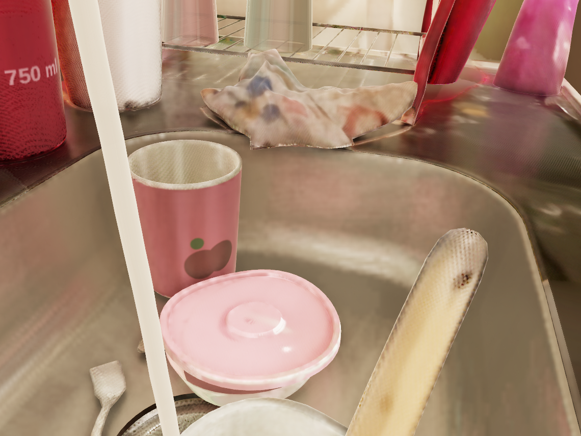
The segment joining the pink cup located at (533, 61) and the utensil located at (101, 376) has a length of 54.1 cm.
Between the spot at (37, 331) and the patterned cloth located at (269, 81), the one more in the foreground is the spot at (37, 331).
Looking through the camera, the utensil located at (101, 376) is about 31.5 cm away.
